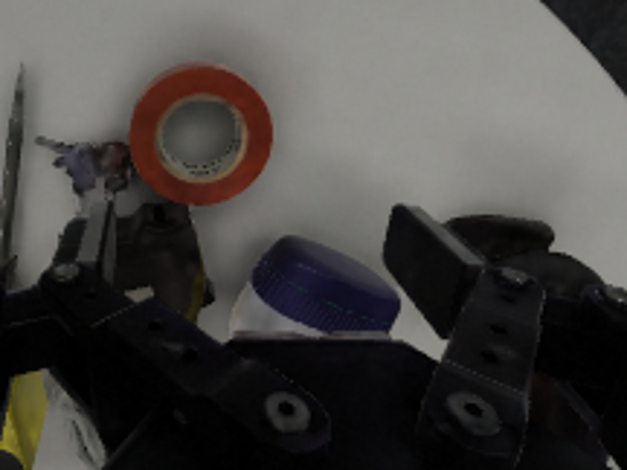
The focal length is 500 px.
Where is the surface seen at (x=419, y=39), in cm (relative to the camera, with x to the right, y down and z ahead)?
(4.4, -9.3, 24.6)

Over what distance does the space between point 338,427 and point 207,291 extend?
0.567 feet

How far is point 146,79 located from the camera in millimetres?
214

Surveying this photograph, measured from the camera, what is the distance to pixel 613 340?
0.409 feet

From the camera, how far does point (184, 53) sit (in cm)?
21.4

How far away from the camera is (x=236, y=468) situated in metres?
0.074

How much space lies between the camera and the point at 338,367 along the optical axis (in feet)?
0.316

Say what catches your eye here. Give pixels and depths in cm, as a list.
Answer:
- red tape roll (198, 184): 22.6 cm

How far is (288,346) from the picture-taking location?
0.098 meters

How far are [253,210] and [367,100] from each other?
0.078m

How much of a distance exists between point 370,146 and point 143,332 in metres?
0.200

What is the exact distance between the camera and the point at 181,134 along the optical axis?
232 millimetres

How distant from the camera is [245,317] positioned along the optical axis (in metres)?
0.253

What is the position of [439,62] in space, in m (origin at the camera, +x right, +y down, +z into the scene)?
(0.054, -0.084, 0.255)
